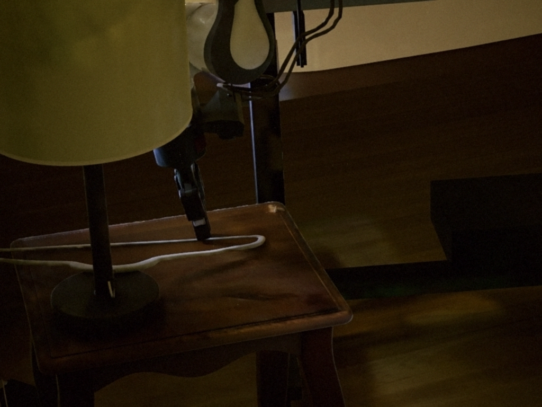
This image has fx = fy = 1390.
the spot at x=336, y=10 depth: 2.8 m
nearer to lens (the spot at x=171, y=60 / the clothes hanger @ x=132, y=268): the spot at x=171, y=60
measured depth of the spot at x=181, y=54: 1.7 m
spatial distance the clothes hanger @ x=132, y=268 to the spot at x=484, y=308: 1.1 m
